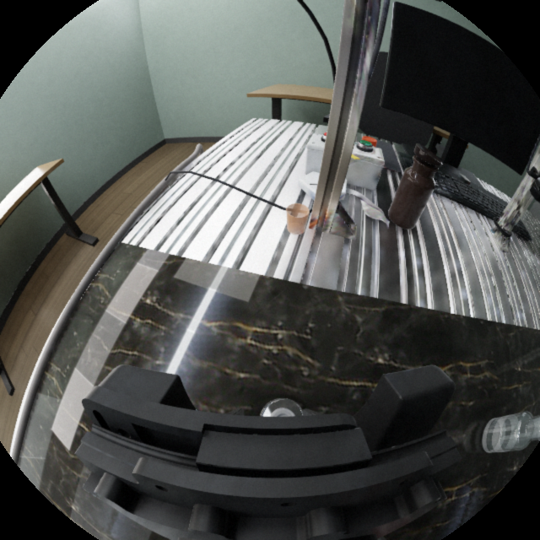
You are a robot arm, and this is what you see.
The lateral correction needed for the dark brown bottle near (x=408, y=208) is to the right.
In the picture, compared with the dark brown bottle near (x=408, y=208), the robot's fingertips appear lower.
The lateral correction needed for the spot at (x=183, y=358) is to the left.
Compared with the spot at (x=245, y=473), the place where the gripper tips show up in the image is higher.
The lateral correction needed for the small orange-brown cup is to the right.
